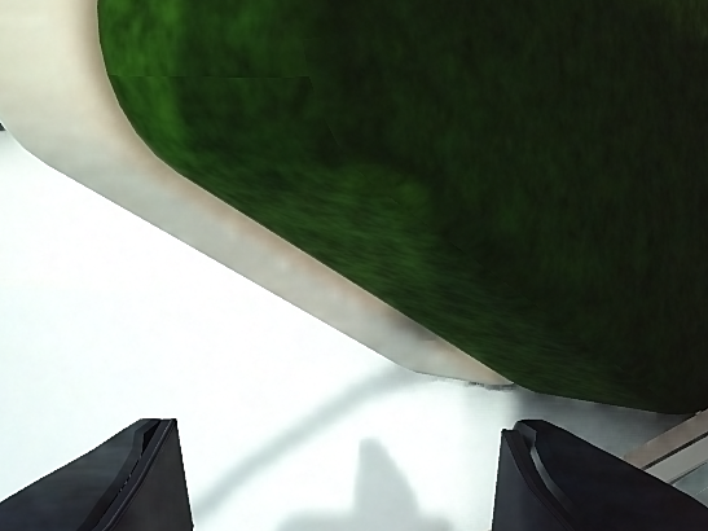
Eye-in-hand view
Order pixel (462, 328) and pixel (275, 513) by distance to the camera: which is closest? Pixel (462, 328)
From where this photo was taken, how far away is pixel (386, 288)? 13 cm
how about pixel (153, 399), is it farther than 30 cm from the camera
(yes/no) No
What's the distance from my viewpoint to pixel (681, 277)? 14 cm
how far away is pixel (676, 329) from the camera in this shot 14 cm
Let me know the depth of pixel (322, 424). 18 cm
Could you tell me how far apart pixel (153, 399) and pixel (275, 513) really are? 3 cm
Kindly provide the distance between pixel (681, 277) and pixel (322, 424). 7 cm
